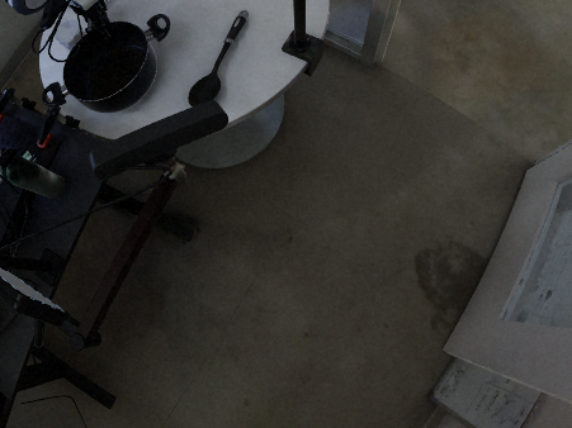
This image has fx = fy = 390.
Camera-to-black pot at pixel 91,58 range? Report lengths in cm. Answer: Around 94 cm.
Need depth of the surface at 116,307 from the camera. Report lengths in cm. Answer: It's about 155 cm away.
I'd like the distance from the camera to the surface at 453,289. Report lengths in cm. Answer: Roughly 152 cm.
